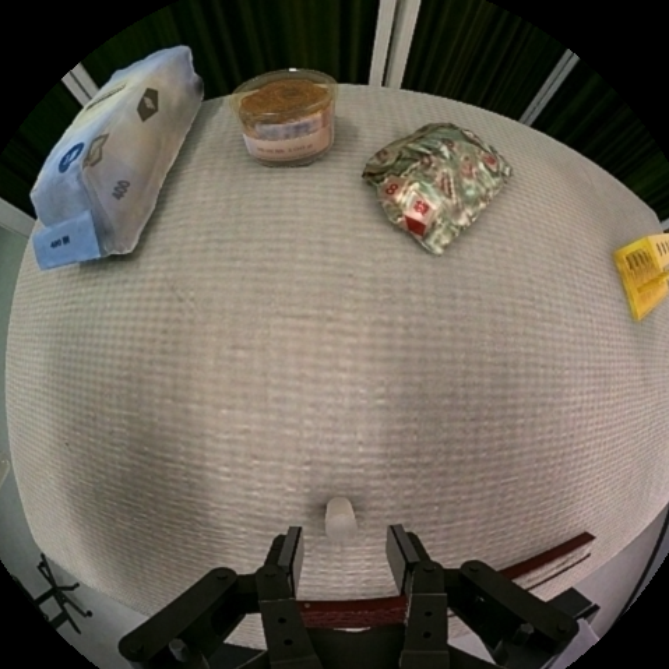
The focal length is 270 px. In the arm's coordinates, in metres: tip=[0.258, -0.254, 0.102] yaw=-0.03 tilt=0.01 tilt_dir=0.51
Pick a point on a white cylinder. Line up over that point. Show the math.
White cylinder: pixel (340, 510)
Where the gripper would land: (344, 530)
Error right in the picture: about -0.002 m
Error up in the picture: about 0.011 m
Picture right, in the arm's axes = (cos(yaw), sin(yaw)) = (cos(-0.03), sin(-0.03)) = (1.000, -0.030)
Picture up, in the arm's axes = (-sin(yaw), cos(yaw)) = (0.030, 1.000)
Move = error right * picture right + error up * picture up = -0.002 * (1.000, -0.030) + 0.011 * (0.030, 1.000) = (-0.002, 0.011) m
Target = tip + move = (0.258, -0.254) + (-0.002, 0.011) = (0.256, -0.243) m
Distance to move = sqrt((-0.002)^2 + 0.011^2) = 0.011 m
Lined up already (within 0.02 m)? 0.011 < 0.02, so yes
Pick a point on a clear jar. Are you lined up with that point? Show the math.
Clear jar: pixel (263, 140)
Where the gripper would land: (344, 530)
Error right in the picture: about -0.057 m
Error up in the picture: about 0.261 m
Picture right, in the arm's axes = (cos(yaw), sin(yaw)) = (cos(-0.03), sin(-0.03)) = (1.000, -0.030)
Picture up, in the arm's axes = (-sin(yaw), cos(yaw)) = (0.030, 1.000)
Move = error right * picture right + error up * picture up = -0.057 * (1.000, -0.030) + 0.261 * (0.030, 1.000) = (-0.049, 0.263) m
Target = tip + move = (0.258, -0.254) + (-0.049, 0.263) = (0.209, 0.009) m
Distance to move = sqrt((-0.049)^2 + 0.263^2) = 0.268 m
Lined up (within 0.02 m)? 0.268 >= 0.02, so no
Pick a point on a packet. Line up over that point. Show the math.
Packet: pixel (414, 187)
Where the gripper would land: (344, 530)
Error right in the picture: about 0.052 m
Error up in the picture: about 0.222 m
Picture right, in the arm's axes = (cos(yaw), sin(yaw)) = (cos(-0.03), sin(-0.03)) = (1.000, -0.030)
Picture up, in the arm's axes = (-sin(yaw), cos(yaw)) = (0.030, 1.000)
Move = error right * picture right + error up * picture up = 0.052 * (1.000, -0.030) + 0.222 * (0.030, 1.000) = (0.059, 0.220) m
Target = tip + move = (0.258, -0.254) + (0.059, 0.220) = (0.317, -0.034) m
Distance to move = sqrt(0.059^2 + 0.220^2) = 0.228 m
Lined up already (within 0.02 m)? 0.228 >= 0.02, so no
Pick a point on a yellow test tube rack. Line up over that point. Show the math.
Yellow test tube rack: pixel (625, 278)
Where the gripper would land: (344, 530)
Error right in the picture: about 0.355 m
Error up in the picture: about 0.198 m
Picture right, in the arm's axes = (cos(yaw), sin(yaw)) = (cos(-0.03), sin(-0.03)) = (1.000, -0.030)
Picture up, in the arm's axes = (-sin(yaw), cos(yaw)) = (0.030, 1.000)
Move = error right * picture right + error up * picture up = 0.355 * (1.000, -0.030) + 0.198 * (0.030, 1.000) = (0.361, 0.187) m
Target = tip + move = (0.258, -0.254) + (0.361, 0.187) = (0.619, -0.067) m
Distance to move = sqrt(0.361^2 + 0.187^2) = 0.407 m
Lined up already (within 0.02 m)? 0.407 >= 0.02, so no
